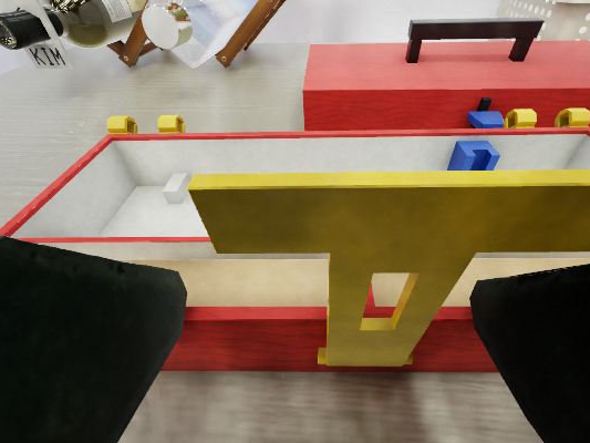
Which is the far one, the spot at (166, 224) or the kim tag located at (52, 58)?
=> the kim tag located at (52, 58)
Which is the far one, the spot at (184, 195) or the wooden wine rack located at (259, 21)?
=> the wooden wine rack located at (259, 21)
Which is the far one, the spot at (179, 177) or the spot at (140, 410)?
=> the spot at (179, 177)
